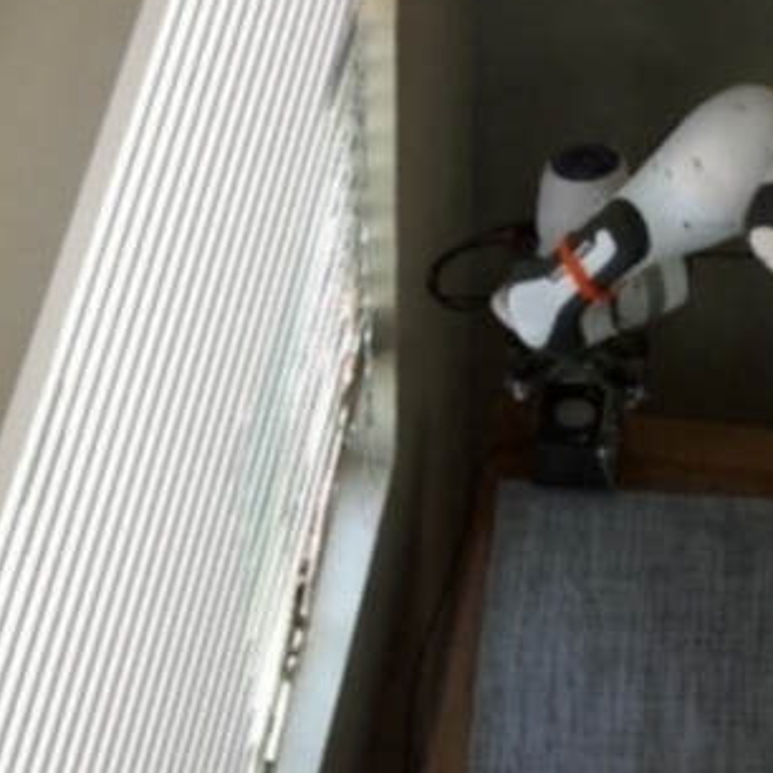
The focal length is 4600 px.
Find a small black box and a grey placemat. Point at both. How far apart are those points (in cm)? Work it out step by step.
Small black box: pixel (564, 440), depth ≈ 456.4 cm
Grey placemat: pixel (678, 706), depth ≈ 439.2 cm
Offset across the image ≈ 26.8 cm
Depth offset = 456.4 - 439.2 = 17.2 cm
Total distance = √(offset across the image² + depth offset²) = √(26.8² + 17.2²) = 31.8 cm
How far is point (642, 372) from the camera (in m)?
4.518
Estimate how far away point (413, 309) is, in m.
4.485
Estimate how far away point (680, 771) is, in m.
4.332
